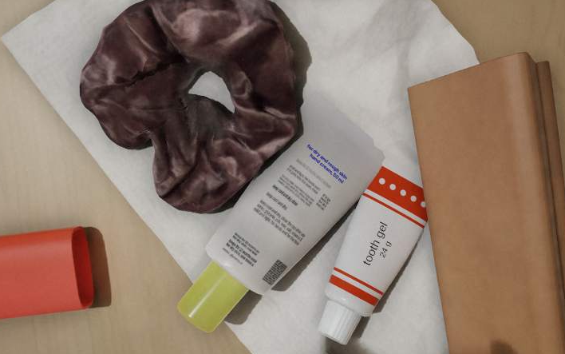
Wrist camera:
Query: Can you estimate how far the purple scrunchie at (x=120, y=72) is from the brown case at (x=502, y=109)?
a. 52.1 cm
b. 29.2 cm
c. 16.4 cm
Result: c
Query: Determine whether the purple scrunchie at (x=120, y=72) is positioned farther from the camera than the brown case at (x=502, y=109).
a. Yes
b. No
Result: a
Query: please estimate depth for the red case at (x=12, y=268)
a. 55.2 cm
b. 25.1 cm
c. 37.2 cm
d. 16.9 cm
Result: b
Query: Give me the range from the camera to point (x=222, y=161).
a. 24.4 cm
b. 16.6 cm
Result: a
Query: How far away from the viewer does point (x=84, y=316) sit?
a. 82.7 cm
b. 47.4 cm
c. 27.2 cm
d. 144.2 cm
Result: c
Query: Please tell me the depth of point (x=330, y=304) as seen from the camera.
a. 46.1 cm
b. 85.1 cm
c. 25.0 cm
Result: c
